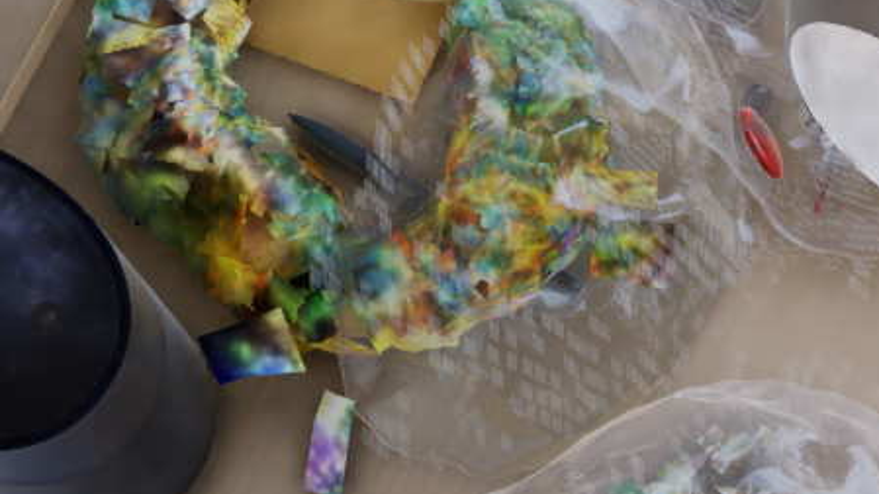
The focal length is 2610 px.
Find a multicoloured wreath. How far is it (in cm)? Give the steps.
Pixel: (515, 153)
Edge pixels: (196, 270), (626, 13)
Apparent size = √((626 − 196)² + (270 − 13)²) = 501 px
Real size ≈ 19.4 cm
Depth = focal length × real size / apparent size = 2610 × 19.4 / 501 = 101.1 cm
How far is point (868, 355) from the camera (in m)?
1.032
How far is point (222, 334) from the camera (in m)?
0.985
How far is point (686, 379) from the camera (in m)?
1.032
